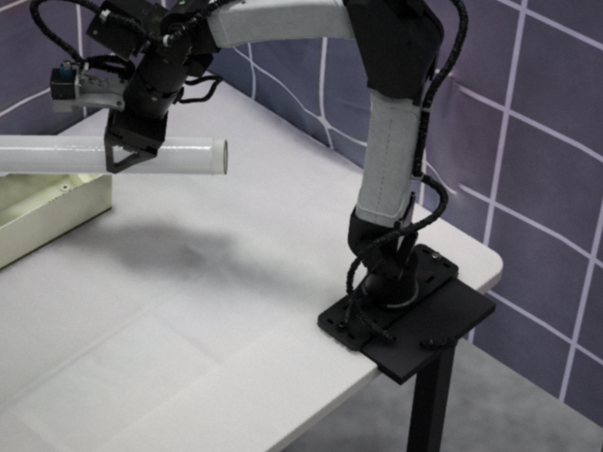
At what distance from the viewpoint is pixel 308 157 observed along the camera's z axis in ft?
7.322

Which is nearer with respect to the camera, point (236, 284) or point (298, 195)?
point (236, 284)

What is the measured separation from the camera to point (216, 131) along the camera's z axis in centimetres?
226.6

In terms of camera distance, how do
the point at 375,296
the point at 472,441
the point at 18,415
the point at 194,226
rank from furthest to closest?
the point at 472,441
the point at 194,226
the point at 375,296
the point at 18,415

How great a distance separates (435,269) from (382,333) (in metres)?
0.146

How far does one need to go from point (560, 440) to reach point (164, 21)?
1345 millimetres

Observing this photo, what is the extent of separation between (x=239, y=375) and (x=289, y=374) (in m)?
0.059

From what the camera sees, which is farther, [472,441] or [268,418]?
[472,441]

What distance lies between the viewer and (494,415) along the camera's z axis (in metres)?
2.886

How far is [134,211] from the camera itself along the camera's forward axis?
7.000ft

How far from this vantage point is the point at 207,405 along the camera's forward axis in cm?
188.6

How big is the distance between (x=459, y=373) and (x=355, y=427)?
23.7 centimetres

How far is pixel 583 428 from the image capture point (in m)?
2.873

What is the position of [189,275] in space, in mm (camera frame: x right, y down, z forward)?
(-142, 63, 2047)

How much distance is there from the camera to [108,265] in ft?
6.739

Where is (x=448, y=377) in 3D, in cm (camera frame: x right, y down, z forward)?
(20.2, 21.0, 223.0)

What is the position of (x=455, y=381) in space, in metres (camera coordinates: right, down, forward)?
(0.281, 0.283, 2.944)

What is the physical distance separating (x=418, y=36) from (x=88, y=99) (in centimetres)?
42.5

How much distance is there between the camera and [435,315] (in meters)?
2.004

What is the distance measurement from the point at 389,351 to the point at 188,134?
0.491 metres

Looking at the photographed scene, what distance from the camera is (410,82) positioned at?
68.49 inches

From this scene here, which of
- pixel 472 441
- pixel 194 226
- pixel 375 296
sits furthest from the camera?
pixel 472 441

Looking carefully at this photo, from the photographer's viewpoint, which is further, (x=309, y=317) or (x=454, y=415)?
(x=454, y=415)
